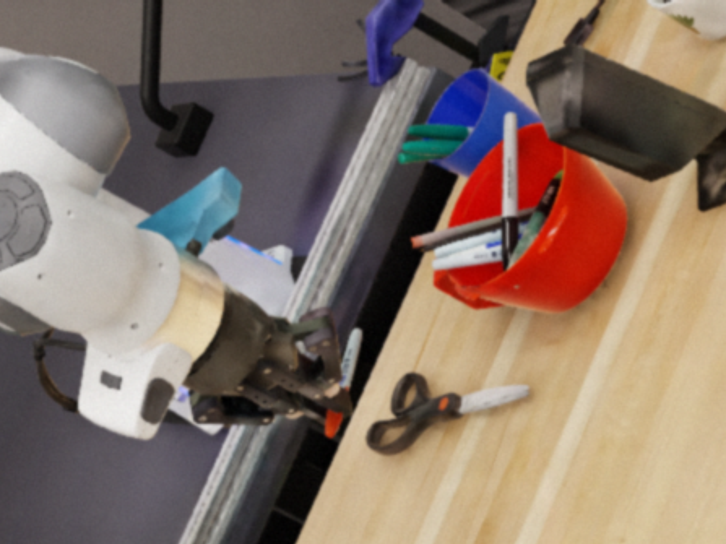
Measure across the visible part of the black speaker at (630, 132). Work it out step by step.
Physical size ≈ 6.8 cm
Edge pixels: (615, 167), (655, 79)
Apparent size = √((655 − 615)² + (167 − 79)²) = 97 px
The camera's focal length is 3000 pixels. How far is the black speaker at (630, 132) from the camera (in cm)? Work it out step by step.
Depth = focal length × physical size / apparent size = 3000 × 6.8 / 97 = 210.3 cm
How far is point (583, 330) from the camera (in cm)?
221.2
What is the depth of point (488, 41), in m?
2.74
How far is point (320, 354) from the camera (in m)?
2.07
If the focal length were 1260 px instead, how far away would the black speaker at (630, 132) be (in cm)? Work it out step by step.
Depth = focal length × physical size / apparent size = 1260 × 6.8 / 97 = 88.3 cm
